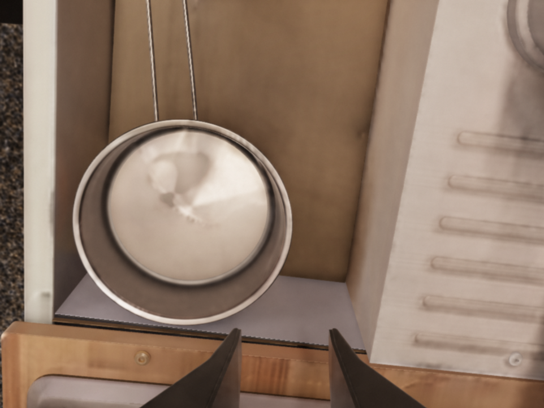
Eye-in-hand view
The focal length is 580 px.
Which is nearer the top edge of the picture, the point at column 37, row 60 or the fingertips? the point at column 37, row 60
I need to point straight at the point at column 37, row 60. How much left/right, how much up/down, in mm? left by 99; up by 101
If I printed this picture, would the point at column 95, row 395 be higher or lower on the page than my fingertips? lower
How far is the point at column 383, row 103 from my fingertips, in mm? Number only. 152
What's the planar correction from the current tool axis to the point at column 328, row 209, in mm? right by 24; up by 27
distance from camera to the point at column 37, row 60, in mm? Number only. 231
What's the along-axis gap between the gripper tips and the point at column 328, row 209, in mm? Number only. 145
